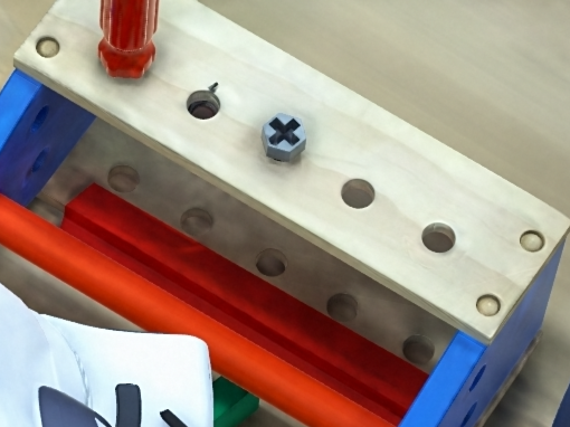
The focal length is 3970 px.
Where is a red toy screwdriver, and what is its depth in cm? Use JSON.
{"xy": [134, 47], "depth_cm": 172.4}
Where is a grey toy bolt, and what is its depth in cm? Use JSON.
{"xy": [276, 133], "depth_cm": 173.8}
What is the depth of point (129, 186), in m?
1.866
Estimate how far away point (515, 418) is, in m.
1.820
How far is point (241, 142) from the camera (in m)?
1.742
